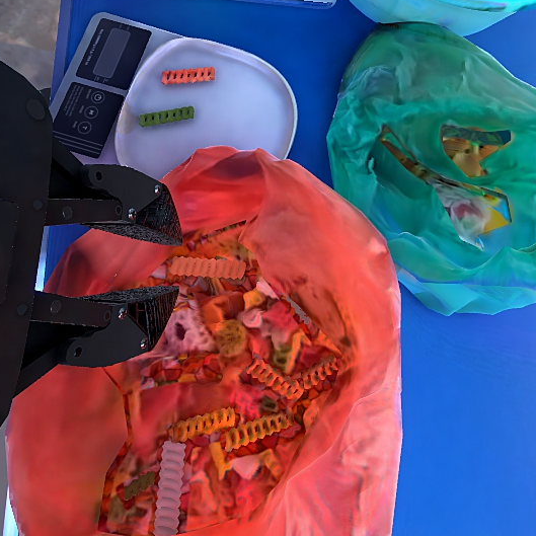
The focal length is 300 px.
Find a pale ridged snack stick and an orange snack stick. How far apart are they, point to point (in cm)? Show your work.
Pale ridged snack stick: at (175, 456), depth ≈ 21.3 cm
Orange snack stick: at (224, 272), depth ≈ 23.6 cm
Gap across the image ≈ 13.2 cm
Depth gap = 23.6 − 21.3 = 2.3 cm
Total distance = √(gap across the image² + depth gap²) = √(13.2² + 2.3²) = 13.4 cm
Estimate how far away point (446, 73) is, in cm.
27.2
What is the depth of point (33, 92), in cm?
6.8
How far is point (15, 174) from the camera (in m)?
0.064
